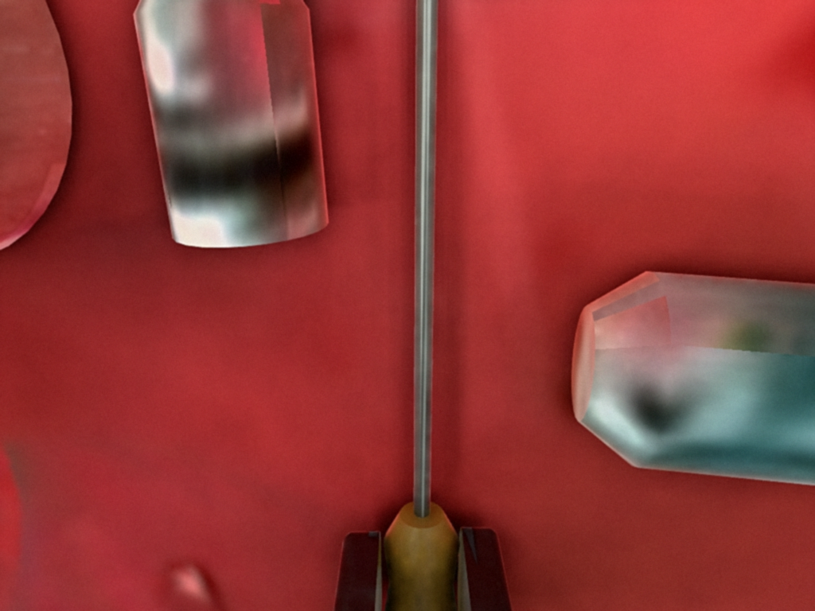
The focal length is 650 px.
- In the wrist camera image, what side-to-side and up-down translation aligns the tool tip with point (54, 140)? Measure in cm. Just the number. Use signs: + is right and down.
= [-5.9, -8.0]
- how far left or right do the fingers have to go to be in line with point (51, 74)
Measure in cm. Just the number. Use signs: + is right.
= -5.7
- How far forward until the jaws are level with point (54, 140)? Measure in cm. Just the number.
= 0.6
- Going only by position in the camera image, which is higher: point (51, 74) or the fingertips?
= point (51, 74)
